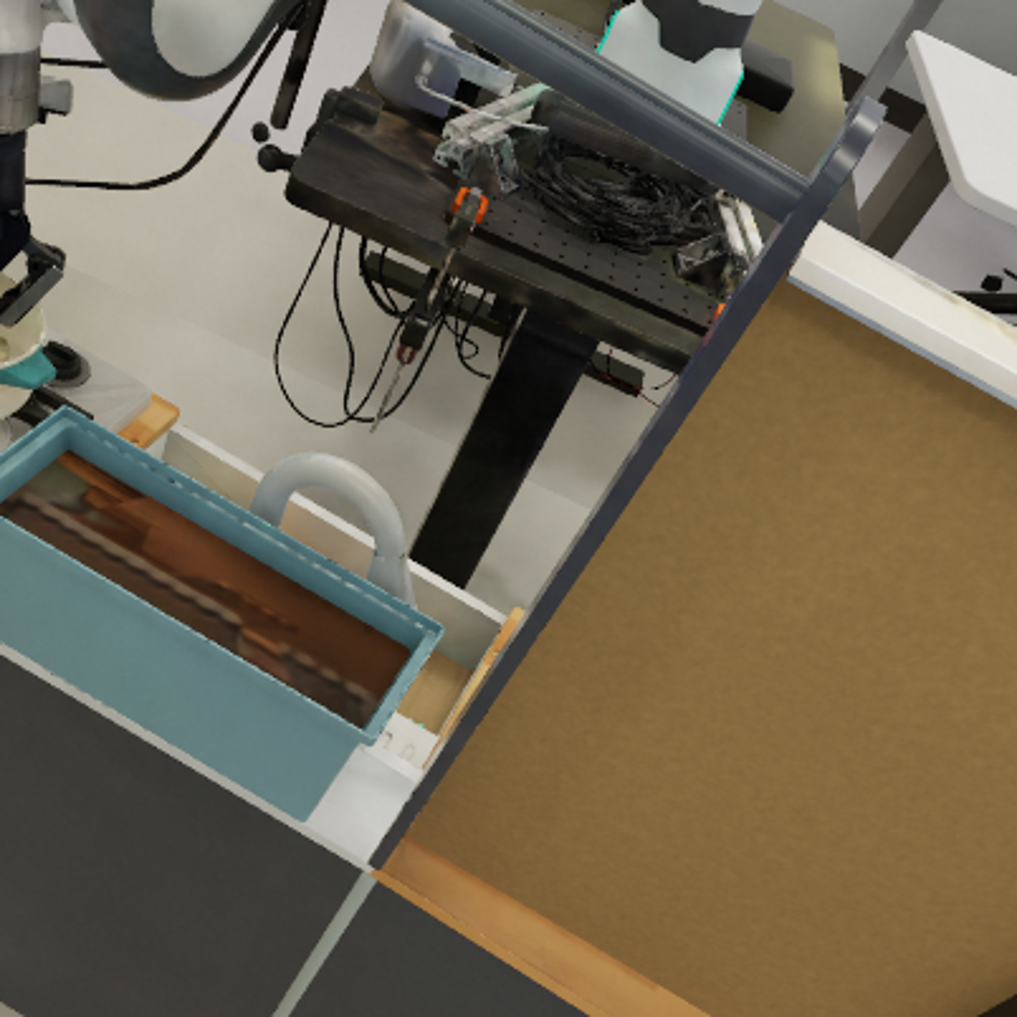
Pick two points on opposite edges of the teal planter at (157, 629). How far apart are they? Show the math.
True span ≈ 14.3 cm
Edge pixels: (110, 708), (233, 503)
Span in the image = √((233 − 110)² + (708 − 503)²) = 239 px
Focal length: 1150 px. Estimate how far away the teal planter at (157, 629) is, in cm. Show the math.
Distance from the camera = focal length × true span ÷ span in the image = 1150 × 14.3 ÷ 239 = 68.8 cm
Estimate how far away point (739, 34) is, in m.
1.136
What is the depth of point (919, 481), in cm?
47.9
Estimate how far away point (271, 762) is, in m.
0.652
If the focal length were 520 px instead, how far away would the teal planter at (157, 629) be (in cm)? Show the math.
Distance from the camera = focal length × true span ÷ span in the image = 520 × 14.3 ÷ 239 = 31.1 cm
